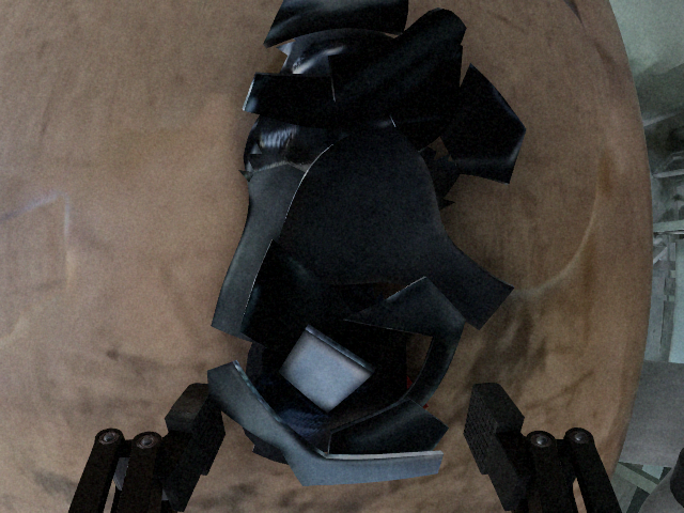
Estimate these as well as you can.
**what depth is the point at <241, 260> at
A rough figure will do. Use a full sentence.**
The camera sees the point at <241, 260> at a depth of 0.10 meters.

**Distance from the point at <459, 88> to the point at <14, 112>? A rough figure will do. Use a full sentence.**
The point at <14, 112> and the point at <459, 88> sit about 0.19 meters from each other.

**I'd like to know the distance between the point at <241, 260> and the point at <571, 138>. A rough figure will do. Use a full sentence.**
The direct distance between the point at <241, 260> and the point at <571, 138> works out to 0.16 meters.

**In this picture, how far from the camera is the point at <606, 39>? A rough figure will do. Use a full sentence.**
The distance from the camera to the point at <606, 39> is 0.15 meters.

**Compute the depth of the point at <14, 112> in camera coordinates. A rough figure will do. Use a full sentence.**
Along the camera's viewing axis, the point at <14, 112> is 0.10 meters out.

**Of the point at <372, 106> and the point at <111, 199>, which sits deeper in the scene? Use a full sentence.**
Of the two, the point at <372, 106> and the point at <111, 199>, the farther is the point at <111, 199>.

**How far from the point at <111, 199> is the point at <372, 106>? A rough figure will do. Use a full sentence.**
The point at <372, 106> and the point at <111, 199> sit about 0.10 meters from each other.

